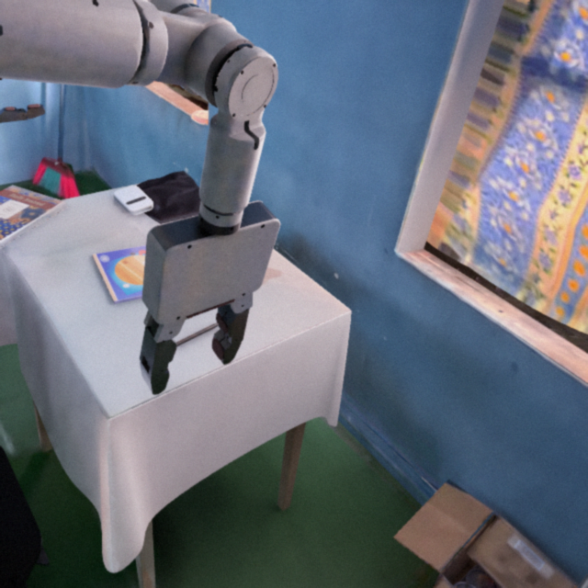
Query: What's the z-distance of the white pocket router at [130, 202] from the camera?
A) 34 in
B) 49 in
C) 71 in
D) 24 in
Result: B)
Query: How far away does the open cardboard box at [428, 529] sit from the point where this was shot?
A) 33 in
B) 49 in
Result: B)
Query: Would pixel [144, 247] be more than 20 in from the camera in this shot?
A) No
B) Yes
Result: B)
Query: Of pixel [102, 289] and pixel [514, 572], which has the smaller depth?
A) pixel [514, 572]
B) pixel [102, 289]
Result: B)
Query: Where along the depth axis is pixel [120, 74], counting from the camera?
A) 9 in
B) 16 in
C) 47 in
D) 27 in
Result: B)
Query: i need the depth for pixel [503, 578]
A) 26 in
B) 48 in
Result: B)
